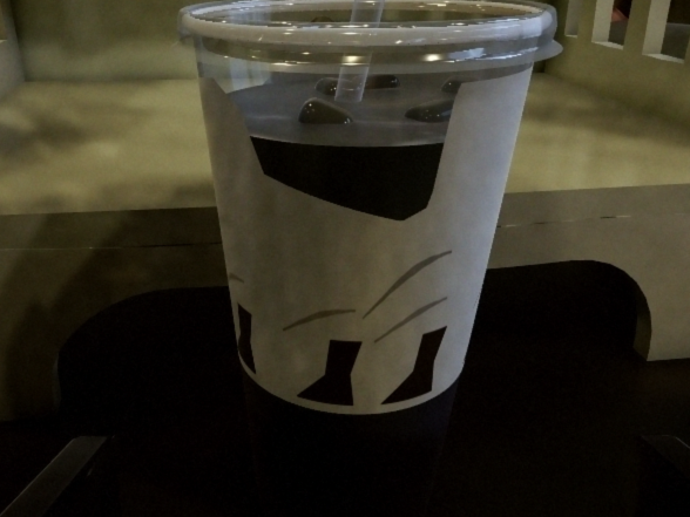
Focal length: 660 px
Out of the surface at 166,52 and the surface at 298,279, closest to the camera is the surface at 298,279.
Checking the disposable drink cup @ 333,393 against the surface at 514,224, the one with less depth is the disposable drink cup @ 333,393.
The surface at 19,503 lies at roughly 9 cm from the camera.
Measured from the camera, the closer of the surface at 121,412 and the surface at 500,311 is the surface at 121,412.
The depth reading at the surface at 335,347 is 16 cm.
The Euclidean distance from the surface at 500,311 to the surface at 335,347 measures 20 cm.
